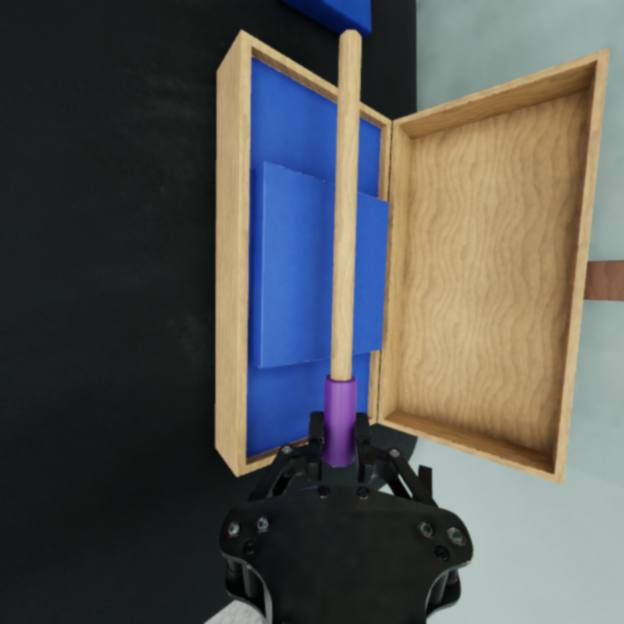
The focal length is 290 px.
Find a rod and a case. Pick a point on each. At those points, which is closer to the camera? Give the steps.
Rod: pixel (344, 268), depth ~ 15.4 cm
Case: pixel (489, 359), depth ~ 22.7 cm
Comparison: 15.4 < 22.7
Closer to the camera: rod
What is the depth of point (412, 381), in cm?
26.5
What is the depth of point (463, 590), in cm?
38.2
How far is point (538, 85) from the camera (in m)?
0.184
